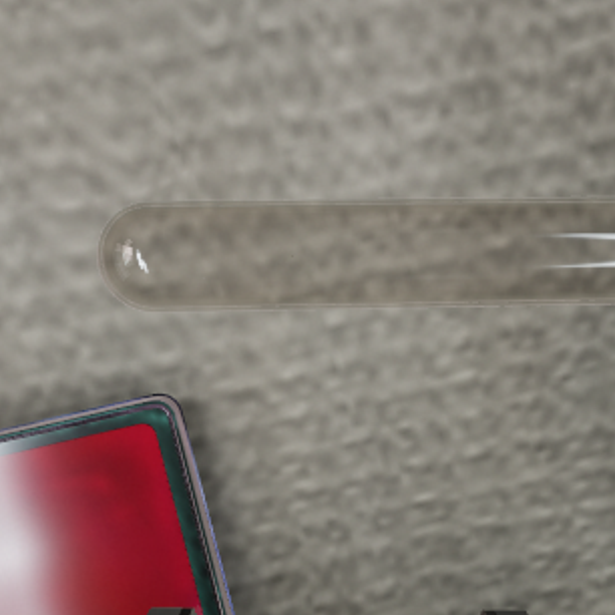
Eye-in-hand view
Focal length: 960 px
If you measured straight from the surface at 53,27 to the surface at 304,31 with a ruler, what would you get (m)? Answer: 0.046 m.
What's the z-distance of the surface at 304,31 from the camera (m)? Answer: 0.188 m.
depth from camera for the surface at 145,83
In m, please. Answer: 0.188 m.
